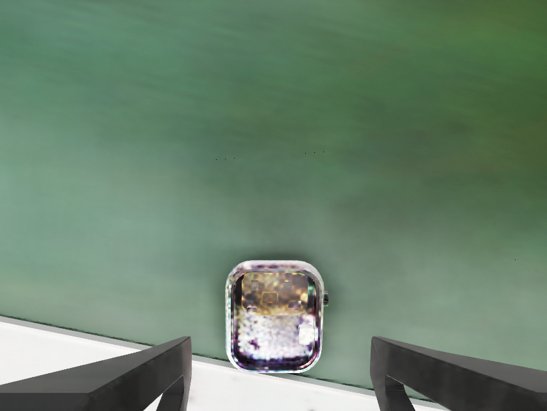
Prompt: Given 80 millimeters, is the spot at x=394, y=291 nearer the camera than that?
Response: nope

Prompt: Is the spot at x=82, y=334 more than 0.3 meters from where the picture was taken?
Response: nope

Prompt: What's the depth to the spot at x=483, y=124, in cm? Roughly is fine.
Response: Depth: 16 centimeters.

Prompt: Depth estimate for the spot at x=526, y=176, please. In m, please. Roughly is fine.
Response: Close to 0.16 meters.

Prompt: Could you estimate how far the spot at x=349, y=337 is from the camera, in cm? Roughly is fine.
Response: The camera is 17 centimeters from the spot at x=349, y=337.

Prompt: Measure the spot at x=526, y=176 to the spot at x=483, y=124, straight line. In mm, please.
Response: Around 28 millimeters.

